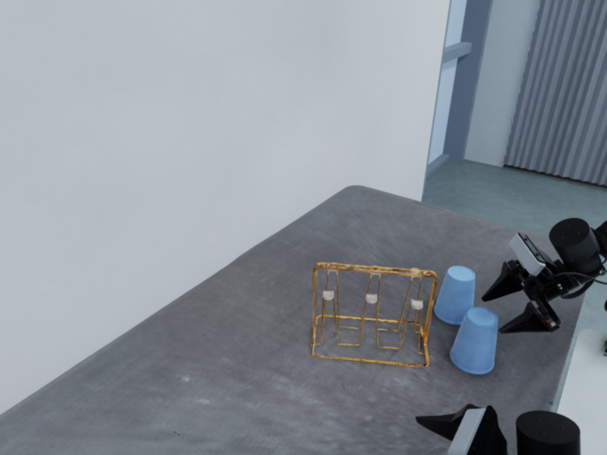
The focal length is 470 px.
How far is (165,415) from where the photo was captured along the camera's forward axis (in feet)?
2.628

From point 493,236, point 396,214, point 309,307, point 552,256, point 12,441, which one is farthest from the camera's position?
point 396,214

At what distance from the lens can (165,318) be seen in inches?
40.13

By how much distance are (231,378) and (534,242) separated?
92.5cm

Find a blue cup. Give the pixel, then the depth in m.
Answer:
(472,349), 0.866 m

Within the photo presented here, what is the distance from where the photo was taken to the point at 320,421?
791 millimetres

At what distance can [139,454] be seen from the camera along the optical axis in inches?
29.01

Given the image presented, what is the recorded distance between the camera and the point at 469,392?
2.775 feet

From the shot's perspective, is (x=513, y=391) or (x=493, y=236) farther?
(x=493, y=236)

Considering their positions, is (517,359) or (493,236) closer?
(517,359)

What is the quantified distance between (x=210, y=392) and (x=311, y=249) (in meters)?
0.526

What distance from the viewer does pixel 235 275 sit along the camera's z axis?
116.0cm

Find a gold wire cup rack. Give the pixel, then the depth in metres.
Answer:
(325, 294), 0.864 metres

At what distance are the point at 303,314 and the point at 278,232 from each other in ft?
1.212

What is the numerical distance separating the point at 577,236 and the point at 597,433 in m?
0.332

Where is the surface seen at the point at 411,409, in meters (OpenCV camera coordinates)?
(0.189, 0.317, 0.814)

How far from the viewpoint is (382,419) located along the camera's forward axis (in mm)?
795

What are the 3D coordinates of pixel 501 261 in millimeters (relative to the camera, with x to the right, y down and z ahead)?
(519, 89, 1221)

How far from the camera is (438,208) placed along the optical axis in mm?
1484
